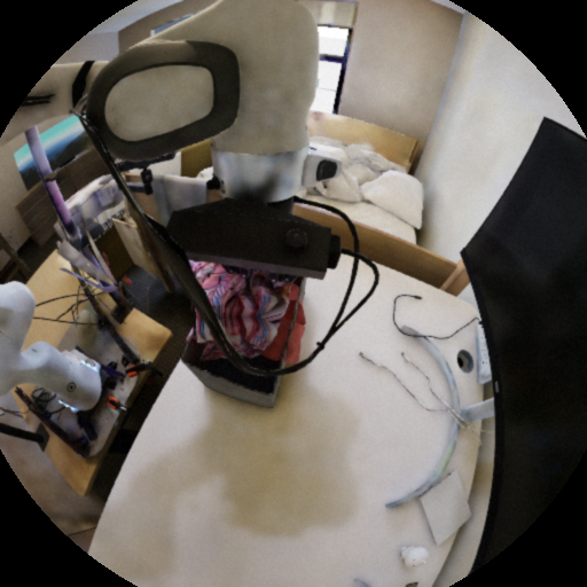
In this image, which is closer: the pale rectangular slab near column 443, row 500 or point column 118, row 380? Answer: the pale rectangular slab near column 443, row 500
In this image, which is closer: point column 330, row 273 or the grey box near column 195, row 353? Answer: the grey box near column 195, row 353
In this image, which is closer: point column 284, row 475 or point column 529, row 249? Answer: point column 529, row 249
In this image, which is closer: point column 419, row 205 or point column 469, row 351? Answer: point column 469, row 351
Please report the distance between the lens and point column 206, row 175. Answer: 1.358 m
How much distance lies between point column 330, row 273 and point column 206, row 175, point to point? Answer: 1.277 m
